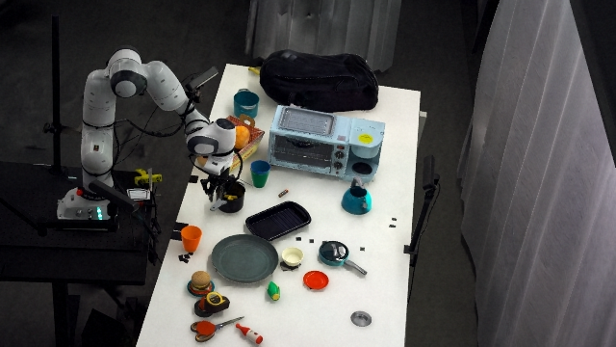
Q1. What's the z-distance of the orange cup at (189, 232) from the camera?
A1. 13.4 feet

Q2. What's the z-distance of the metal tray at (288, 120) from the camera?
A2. 14.5 feet

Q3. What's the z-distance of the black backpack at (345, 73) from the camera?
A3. 15.7 feet

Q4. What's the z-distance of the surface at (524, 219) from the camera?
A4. 13.9 feet

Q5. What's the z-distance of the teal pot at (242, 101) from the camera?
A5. 15.7 feet

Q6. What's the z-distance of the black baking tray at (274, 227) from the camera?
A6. 13.8 feet

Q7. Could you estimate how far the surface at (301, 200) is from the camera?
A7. 14.3 feet

